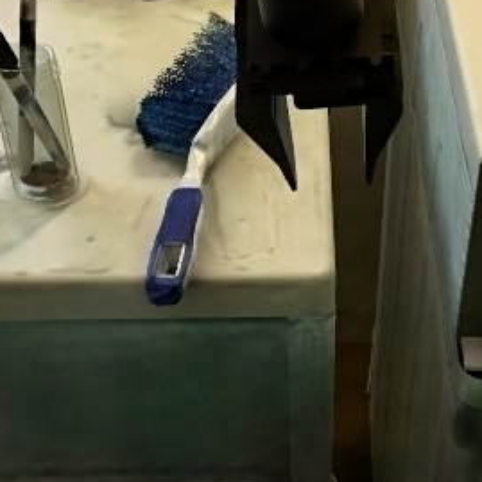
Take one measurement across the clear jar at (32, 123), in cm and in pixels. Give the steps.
Physical span ≈ 4.4 cm
Edges: (0, 131), (67, 116)
Span in the image = √((67 - 0)² + (131 - 116)²) = 69 px
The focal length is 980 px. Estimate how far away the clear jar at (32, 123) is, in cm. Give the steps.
Depth = focal length × physical span / span in the image = 980 × 4.4 / 69 = 62.5 cm
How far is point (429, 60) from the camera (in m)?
0.894
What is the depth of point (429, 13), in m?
0.898
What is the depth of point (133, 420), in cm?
70.9
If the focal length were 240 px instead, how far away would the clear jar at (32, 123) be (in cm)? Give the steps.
Depth = focal length × physical span / span in the image = 240 × 4.4 / 69 = 15.3 cm
